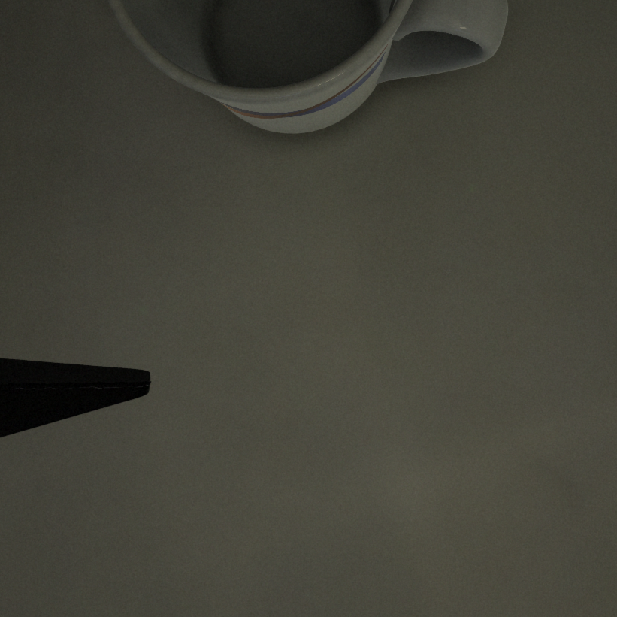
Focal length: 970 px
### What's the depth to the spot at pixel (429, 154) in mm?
337

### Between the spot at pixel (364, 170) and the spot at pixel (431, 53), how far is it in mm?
52

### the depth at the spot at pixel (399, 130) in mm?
338

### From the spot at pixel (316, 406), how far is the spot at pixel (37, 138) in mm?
139

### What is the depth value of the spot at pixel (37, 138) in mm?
348

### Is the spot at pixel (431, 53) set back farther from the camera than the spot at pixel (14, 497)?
no

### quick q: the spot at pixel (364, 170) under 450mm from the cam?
yes

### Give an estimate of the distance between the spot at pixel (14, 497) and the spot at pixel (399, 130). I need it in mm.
190

